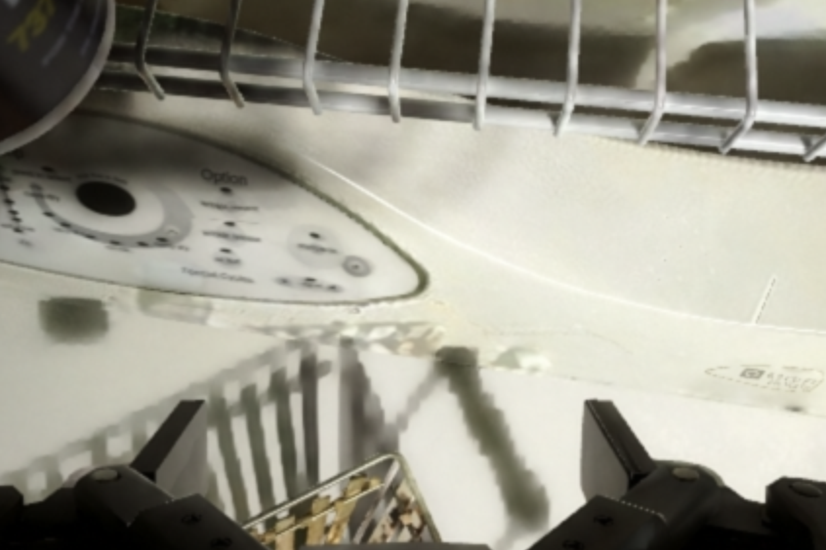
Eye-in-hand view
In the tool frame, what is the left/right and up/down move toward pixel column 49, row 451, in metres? 0.212 m to the left; 0.139 m down
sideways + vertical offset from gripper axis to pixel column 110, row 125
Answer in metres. 0.146 m to the left; 0.062 m up
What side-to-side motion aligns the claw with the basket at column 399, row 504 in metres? 0.001 m to the right
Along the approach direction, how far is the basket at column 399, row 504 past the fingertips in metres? Approx. 0.193 m
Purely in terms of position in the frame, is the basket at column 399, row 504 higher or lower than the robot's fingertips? Lower
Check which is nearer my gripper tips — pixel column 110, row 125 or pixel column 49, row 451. Pixel column 110, row 125
